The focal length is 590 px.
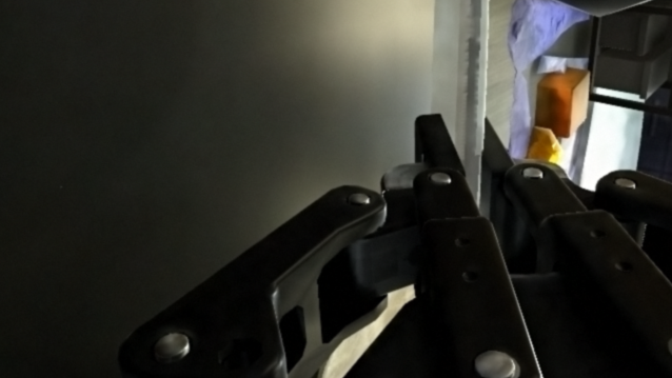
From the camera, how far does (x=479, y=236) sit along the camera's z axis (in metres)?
0.100

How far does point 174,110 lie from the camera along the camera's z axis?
29.3 cm

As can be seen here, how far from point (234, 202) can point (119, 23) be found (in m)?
0.119

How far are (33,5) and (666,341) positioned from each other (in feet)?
0.787

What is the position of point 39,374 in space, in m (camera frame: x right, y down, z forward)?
(-0.128, 0.079, 0.286)

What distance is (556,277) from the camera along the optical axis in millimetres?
101

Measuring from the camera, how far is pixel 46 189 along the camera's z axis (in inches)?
10.25

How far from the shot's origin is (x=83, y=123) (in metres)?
0.262

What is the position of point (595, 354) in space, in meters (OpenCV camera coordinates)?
(0.037, 0.023, 0.085)

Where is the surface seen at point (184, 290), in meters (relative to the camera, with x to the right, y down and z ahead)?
(-0.079, 0.052, 0.334)

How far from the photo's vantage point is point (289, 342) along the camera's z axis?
0.116 metres

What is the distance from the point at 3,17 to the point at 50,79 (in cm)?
2.9

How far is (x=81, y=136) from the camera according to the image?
0.865 feet

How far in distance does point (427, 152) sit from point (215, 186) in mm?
199

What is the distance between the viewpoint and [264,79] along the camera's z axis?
33.0 centimetres

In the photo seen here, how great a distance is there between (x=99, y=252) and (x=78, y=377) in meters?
0.061

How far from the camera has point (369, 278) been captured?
127mm
